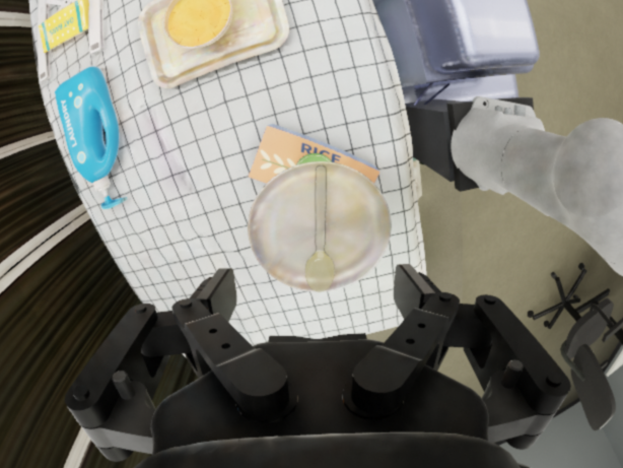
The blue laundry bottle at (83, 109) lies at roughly 0.37 metres from the camera.
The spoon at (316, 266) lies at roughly 0.29 metres from the camera.
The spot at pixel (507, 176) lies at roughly 0.33 metres from the camera.
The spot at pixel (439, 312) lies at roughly 0.09 metres from the camera.
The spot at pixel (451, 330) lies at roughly 0.10 metres from the camera.
